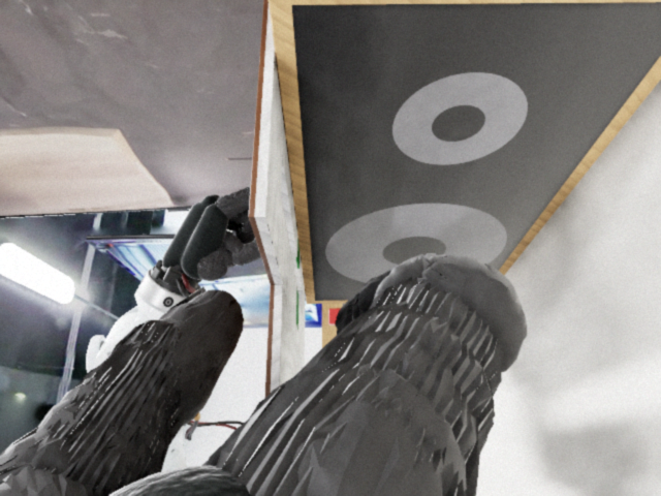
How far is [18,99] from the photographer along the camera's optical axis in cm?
98.3

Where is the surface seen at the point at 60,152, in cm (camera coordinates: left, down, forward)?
(68.4, -24.2, 118.9)

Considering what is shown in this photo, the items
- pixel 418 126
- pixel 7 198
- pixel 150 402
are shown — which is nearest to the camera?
pixel 150 402

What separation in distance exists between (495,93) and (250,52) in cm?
84.6

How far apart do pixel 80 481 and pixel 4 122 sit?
125.3cm

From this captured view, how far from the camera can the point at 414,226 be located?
149 millimetres

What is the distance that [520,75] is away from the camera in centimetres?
9.5

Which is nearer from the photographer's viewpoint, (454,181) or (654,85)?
(654,85)

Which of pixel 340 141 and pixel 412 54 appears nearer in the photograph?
pixel 412 54

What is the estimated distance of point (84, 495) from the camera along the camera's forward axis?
6.8 centimetres

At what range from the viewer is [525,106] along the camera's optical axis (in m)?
0.103

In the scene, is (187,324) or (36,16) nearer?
(187,324)

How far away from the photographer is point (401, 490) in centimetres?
3.7

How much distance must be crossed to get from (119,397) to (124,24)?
875mm

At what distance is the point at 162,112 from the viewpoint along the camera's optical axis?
1030 mm

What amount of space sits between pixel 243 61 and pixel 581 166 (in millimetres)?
859

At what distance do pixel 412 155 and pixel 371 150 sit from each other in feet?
0.035

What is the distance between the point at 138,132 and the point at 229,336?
1.124m

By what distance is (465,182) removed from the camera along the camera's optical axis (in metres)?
0.128

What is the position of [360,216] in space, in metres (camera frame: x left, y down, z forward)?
(-0.009, -0.010, 0.143)

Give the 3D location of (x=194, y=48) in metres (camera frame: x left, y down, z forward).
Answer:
(0.245, -0.361, 0.848)

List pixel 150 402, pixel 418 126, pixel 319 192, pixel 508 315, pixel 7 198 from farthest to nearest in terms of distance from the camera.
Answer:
pixel 7 198 → pixel 319 192 → pixel 418 126 → pixel 150 402 → pixel 508 315

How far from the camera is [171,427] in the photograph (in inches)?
3.51
